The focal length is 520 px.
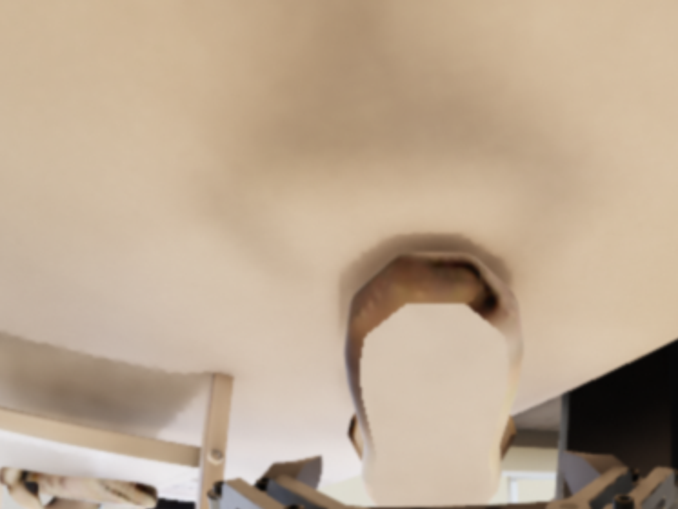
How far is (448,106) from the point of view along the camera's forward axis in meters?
0.153

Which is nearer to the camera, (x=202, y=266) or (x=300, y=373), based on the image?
(x=202, y=266)

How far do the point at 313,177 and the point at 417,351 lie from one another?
9.3cm

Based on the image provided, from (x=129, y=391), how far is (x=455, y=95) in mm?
404

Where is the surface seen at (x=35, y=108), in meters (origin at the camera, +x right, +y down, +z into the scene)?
(-0.104, -0.053, 0.156)

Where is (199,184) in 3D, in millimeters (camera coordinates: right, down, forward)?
(-53, -27, 191)

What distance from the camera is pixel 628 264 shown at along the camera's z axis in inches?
8.56

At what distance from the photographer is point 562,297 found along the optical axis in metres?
0.249

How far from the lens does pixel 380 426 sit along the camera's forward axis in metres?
0.285

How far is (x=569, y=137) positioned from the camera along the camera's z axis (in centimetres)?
15.7

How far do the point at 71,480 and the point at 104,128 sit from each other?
515mm

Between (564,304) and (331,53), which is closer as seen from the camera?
(331,53)

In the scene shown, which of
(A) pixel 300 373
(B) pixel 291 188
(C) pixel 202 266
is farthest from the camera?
(A) pixel 300 373

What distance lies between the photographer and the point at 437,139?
0.165 m

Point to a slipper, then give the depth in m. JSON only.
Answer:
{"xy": [462, 357], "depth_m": 0.228}

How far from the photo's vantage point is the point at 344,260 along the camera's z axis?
0.233m

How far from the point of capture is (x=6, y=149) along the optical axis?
0.565 feet

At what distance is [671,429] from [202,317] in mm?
381
